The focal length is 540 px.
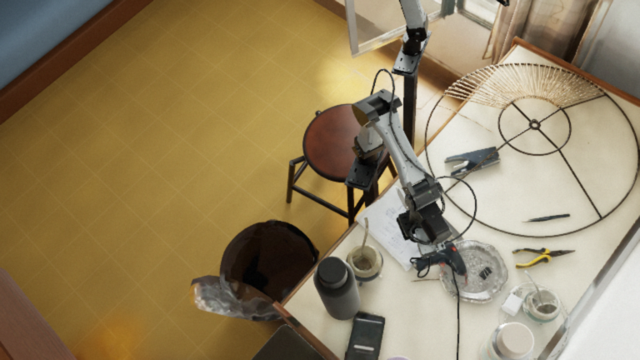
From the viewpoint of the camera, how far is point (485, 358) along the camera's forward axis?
1.317m

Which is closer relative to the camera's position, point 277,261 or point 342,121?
point 342,121

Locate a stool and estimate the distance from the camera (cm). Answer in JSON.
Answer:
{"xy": [317, 145], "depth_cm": 209.5}

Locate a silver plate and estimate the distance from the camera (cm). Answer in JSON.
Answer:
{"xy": [473, 284], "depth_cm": 148.5}

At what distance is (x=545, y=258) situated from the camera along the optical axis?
1.478 meters

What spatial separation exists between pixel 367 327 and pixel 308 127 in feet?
3.062

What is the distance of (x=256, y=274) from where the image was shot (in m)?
2.334

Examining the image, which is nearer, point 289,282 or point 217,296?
point 217,296

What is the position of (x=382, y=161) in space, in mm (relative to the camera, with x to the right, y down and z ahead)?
(235, -71, 2026)

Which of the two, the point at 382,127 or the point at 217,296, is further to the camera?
the point at 217,296

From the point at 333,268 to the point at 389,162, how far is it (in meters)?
1.143

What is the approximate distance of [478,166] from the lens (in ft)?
5.347

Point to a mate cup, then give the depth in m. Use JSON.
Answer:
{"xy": [365, 273], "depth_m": 1.430}

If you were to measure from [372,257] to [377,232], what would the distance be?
0.137 meters

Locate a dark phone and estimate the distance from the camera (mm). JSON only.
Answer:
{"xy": [361, 344], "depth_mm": 1440}

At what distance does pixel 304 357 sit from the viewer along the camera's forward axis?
143.1 cm

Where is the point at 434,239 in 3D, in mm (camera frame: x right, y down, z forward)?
(279, 145, 1301)

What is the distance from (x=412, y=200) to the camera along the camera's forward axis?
4.184ft

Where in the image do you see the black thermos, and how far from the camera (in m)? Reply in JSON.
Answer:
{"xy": [348, 300], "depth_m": 1.329}

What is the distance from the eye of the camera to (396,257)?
1543 millimetres

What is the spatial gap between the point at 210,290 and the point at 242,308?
143mm

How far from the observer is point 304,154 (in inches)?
82.24
